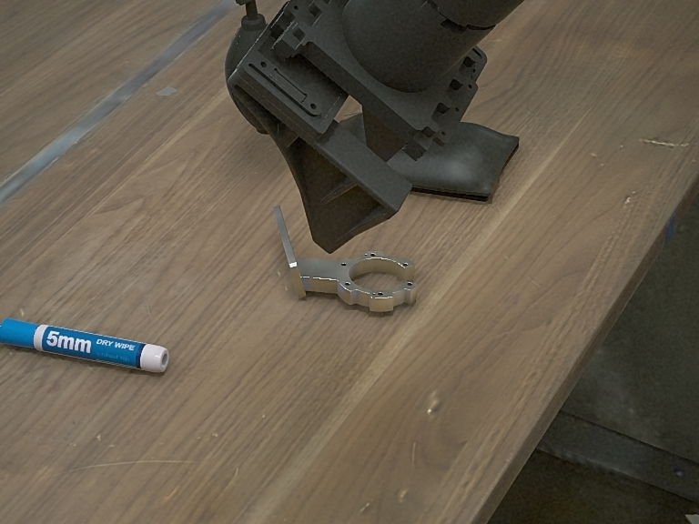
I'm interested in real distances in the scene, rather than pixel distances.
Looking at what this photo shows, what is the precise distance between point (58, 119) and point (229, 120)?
143 millimetres

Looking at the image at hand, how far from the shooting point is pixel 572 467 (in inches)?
84.36

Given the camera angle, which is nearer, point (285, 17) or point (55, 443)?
point (285, 17)

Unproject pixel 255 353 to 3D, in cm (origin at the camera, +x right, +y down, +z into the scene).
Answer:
(-6.3, 6.1, 102.6)

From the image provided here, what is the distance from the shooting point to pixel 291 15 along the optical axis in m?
0.716

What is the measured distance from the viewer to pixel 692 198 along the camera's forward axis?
1184 mm

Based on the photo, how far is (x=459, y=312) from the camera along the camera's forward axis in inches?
41.48

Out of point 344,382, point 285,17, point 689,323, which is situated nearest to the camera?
point 285,17

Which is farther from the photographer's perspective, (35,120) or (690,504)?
(690,504)

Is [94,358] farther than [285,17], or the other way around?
[94,358]

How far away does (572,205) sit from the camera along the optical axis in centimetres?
115.0

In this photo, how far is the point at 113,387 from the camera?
1.004m

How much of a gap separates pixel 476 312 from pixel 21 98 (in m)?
0.473

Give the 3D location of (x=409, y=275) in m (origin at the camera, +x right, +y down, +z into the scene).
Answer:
(0.042, 0.009, 1.080)

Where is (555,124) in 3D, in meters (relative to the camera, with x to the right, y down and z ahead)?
(0.167, -0.112, 1.240)

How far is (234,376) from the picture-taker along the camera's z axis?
1009 mm

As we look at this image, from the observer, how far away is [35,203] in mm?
1174

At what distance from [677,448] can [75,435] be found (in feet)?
4.419

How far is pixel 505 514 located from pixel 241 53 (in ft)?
3.703

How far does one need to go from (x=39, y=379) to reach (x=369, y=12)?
42.2 centimetres

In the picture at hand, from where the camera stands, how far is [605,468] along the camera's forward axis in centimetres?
210.3

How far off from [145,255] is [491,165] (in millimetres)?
272

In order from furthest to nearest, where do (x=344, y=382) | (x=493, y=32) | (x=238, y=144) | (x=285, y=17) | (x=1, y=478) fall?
(x=493, y=32)
(x=238, y=144)
(x=344, y=382)
(x=1, y=478)
(x=285, y=17)
